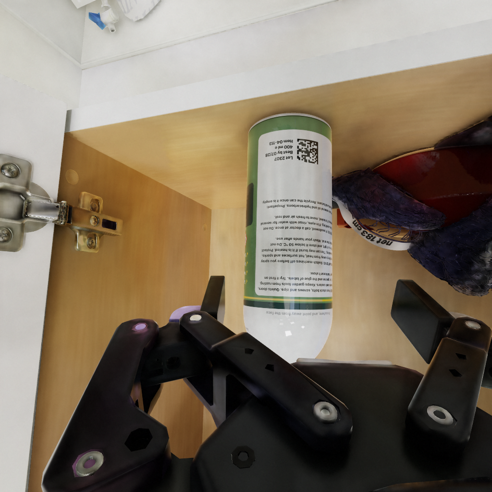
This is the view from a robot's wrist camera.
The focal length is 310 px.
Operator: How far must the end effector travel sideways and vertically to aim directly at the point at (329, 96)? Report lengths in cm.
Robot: Right by 1.9 cm, then up by 10.0 cm
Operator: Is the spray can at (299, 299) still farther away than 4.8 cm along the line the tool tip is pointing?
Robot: No
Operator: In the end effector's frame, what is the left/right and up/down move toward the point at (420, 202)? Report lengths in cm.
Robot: Right by 11.1 cm, then up by 2.5 cm
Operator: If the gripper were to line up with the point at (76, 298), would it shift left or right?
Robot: Left
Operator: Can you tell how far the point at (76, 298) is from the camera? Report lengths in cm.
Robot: 26.6 cm
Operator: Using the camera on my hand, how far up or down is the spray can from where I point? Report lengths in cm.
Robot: Down by 2.2 cm
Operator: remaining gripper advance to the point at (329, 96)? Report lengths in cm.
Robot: 6.3 cm
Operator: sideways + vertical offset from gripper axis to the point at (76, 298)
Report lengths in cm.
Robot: Left by 17.9 cm, then down by 5.4 cm
